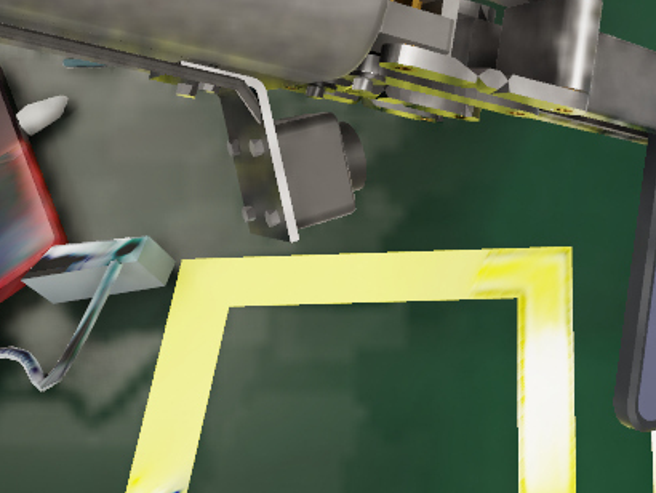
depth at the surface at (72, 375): 47.5 cm
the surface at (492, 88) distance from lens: 19.9 cm
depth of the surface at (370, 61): 20.5 cm
